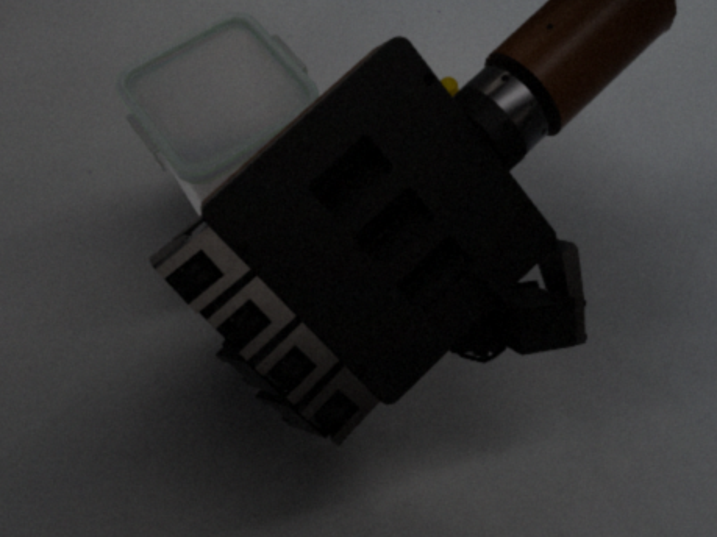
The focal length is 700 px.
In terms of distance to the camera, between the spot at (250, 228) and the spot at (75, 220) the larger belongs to the spot at (75, 220).
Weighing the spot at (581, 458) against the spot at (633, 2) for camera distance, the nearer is the spot at (633, 2).
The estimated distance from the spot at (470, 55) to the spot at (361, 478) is 407 millimeters.
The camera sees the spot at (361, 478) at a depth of 499 millimeters.
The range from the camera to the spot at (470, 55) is 668 millimeters.
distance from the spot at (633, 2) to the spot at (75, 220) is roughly 477 millimeters
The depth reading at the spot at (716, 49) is 654 millimeters.
